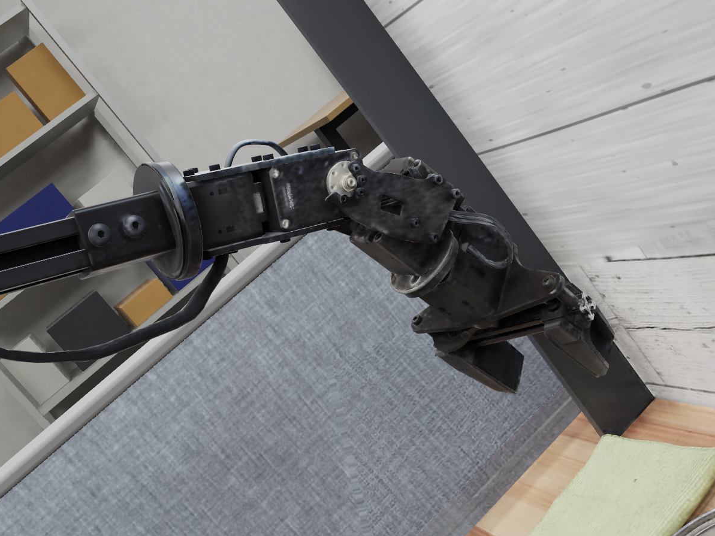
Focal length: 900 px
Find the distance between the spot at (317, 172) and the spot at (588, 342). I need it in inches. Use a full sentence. The straight-line distance between the spot at (317, 172) and the spot at (588, 342) is 6.3 in.
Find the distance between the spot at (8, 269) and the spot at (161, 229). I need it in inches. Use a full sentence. The straight-line distance between the spot at (8, 269) and the spot at (161, 229) is 2.3 in.
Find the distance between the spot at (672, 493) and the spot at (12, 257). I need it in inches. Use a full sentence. The straight-line distance between the spot at (672, 493) and the spot at (12, 257) is 14.4 in.
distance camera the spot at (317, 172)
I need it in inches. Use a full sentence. From where the picture was taken, the spot at (317, 172) is about 15.2 in away.
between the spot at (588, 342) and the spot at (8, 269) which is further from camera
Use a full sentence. Between the spot at (588, 342) and the spot at (8, 269), the object deeper in the scene is the spot at (588, 342).
